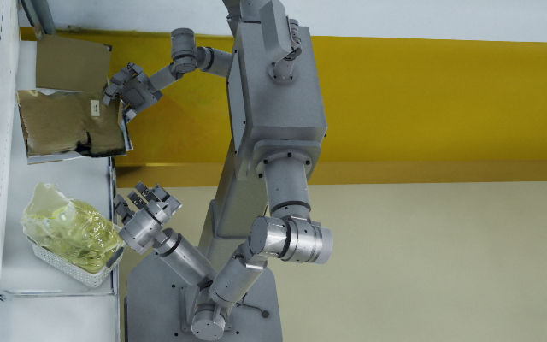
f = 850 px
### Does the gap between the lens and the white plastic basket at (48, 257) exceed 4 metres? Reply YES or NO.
NO

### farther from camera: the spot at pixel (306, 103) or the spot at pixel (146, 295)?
spot at pixel (146, 295)

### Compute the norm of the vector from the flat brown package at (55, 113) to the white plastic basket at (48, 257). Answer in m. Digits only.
0.41

